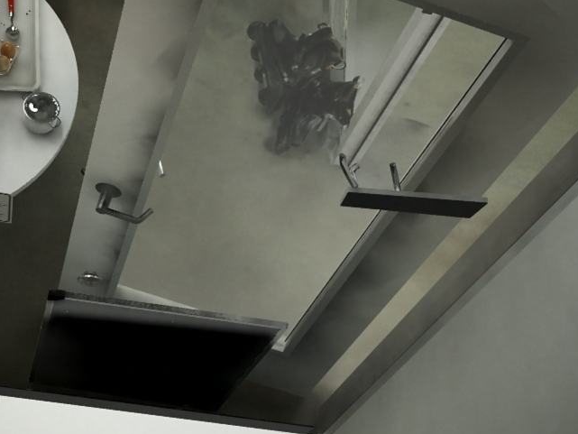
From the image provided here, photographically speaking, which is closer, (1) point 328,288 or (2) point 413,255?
(2) point 413,255

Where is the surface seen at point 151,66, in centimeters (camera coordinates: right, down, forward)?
(-29.1, -31.7, 260.5)

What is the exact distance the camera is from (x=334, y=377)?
13.563 ft

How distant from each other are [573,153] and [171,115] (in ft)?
2.88

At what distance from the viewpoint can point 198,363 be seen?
3.53 m

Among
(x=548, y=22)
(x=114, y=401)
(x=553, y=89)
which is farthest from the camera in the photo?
(x=114, y=401)

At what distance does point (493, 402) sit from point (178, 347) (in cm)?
102.9

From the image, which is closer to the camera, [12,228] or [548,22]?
[548,22]

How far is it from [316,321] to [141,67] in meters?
1.17

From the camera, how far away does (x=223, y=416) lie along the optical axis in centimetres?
388.2

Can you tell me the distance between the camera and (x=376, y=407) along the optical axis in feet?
11.68

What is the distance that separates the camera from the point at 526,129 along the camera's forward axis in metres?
2.51

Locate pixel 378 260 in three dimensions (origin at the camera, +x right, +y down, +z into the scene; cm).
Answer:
(22.6, 11.0, 312.9)

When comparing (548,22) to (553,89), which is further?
(553,89)

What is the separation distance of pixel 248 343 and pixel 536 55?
4.393ft

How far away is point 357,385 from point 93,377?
80.6 cm

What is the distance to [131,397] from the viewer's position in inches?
154.15

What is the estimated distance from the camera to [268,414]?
4.02 m

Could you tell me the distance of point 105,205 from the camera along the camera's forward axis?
10.121 ft

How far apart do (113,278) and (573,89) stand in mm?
1656

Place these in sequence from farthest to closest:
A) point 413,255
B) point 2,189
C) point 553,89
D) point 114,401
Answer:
point 114,401 → point 2,189 → point 413,255 → point 553,89

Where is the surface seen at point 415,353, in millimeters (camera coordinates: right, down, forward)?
(336, 363, 3294)

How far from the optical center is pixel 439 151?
264.3cm
